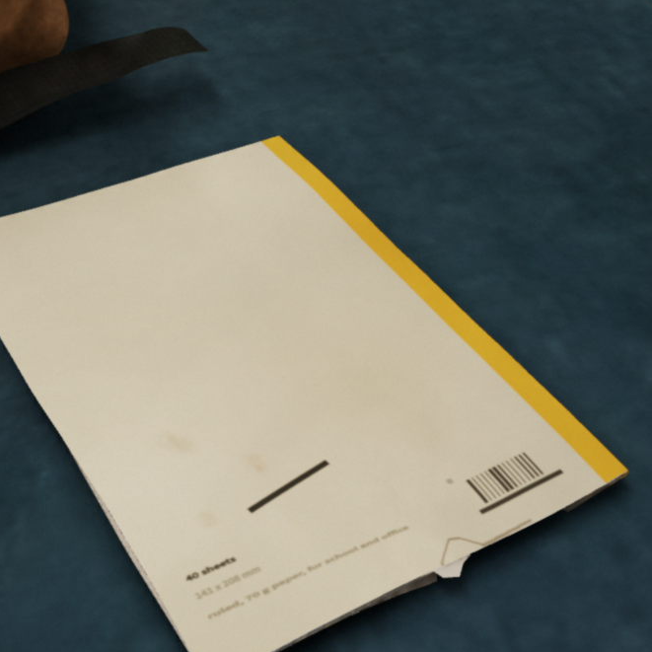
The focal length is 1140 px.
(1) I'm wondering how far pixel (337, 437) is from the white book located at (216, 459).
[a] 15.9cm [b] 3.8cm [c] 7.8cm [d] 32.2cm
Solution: [b]
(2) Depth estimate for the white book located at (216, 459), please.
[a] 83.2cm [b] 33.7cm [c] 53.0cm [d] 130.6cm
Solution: [b]
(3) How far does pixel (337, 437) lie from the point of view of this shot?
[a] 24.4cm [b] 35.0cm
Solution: [b]
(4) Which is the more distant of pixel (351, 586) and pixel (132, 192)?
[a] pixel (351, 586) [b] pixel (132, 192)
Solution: [b]
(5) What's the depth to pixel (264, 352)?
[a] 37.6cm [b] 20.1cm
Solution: [a]
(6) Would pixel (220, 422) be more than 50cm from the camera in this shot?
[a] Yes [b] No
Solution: [b]
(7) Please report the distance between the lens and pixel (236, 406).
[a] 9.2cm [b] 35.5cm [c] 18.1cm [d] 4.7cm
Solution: [b]
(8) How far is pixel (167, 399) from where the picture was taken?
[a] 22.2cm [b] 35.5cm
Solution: [b]
